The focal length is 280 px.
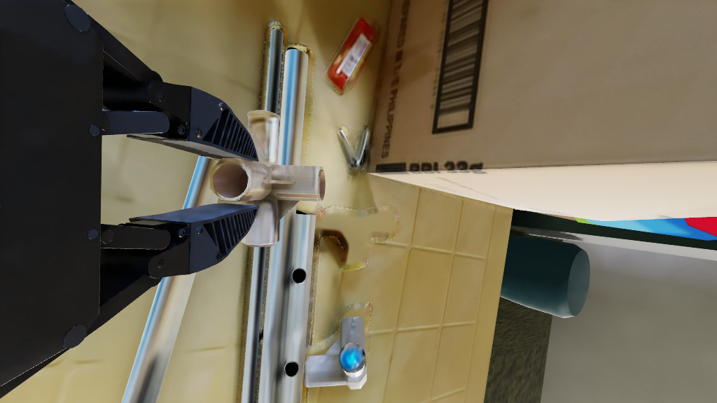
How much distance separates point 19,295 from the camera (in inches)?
2.16

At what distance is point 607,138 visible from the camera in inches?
6.05

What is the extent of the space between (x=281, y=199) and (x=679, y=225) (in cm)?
51.1

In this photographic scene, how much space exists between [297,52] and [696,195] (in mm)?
302

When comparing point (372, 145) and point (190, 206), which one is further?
point (372, 145)

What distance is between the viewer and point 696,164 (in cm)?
13.0

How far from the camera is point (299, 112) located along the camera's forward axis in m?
0.247

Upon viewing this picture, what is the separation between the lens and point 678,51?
0.137m

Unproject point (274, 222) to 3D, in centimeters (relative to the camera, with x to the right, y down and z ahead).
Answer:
(-6.1, 1.5, 20.6)

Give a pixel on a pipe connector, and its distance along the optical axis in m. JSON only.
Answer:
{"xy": [275, 186], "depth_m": 0.198}

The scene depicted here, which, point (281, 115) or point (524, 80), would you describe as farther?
point (281, 115)

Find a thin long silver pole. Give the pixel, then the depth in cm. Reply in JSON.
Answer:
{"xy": [250, 359], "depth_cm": 24.5}

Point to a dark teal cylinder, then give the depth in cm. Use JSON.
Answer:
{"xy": [545, 262], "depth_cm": 169.7}

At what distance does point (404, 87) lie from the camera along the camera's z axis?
0.946 ft

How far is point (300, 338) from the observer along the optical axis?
0.843ft

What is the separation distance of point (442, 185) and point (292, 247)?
0.559 ft

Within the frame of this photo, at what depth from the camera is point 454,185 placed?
0.300 m

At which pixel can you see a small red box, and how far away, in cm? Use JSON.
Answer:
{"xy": [359, 44], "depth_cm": 29.4}

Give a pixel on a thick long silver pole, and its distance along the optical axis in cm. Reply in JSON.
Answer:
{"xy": [269, 373], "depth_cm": 24.5}

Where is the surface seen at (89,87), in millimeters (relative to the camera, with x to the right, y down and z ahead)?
(-61, -26, 65)

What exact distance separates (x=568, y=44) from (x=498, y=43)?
0.050 metres

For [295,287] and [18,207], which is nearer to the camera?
[18,207]
